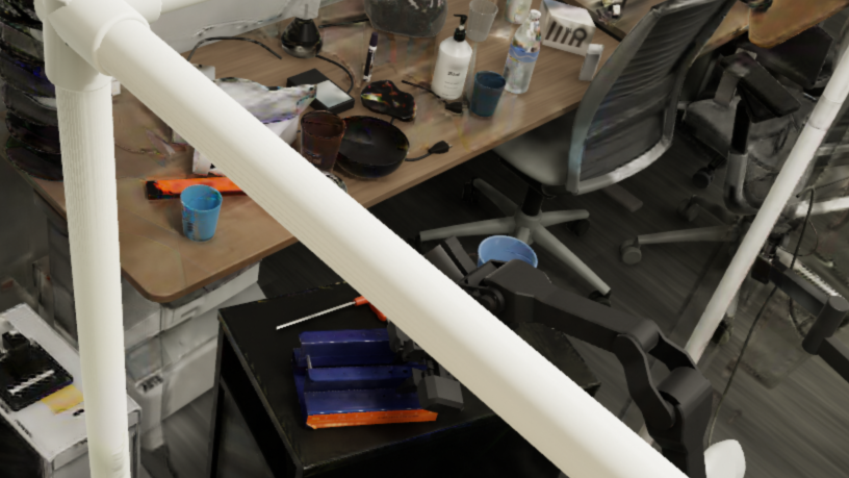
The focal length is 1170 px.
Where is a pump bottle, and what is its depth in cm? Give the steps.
Location: (443, 85)
Opposite edges: (443, 98), (464, 14)
Apparent span = sqrt((464 - 443)^2 + (98 - 14)^2) = 87 px
Physical span: about 19.8 cm
Depth = focal length * physical span / apparent span = 1170 * 19.8 / 87 = 266.3 cm
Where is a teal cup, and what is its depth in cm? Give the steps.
Location: (483, 94)
Opposite edges: (485, 116), (491, 71)
Apparent span = sqrt((491 - 485)^2 + (116 - 71)^2) = 45 px
Physical span: about 10.2 cm
Depth = focal length * physical span / apparent span = 1170 * 10.2 / 45 = 265.2 cm
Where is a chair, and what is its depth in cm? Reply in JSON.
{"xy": [632, 107], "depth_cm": 283.3}
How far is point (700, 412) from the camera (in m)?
1.352
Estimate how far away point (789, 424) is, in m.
3.182
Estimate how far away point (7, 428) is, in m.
2.283
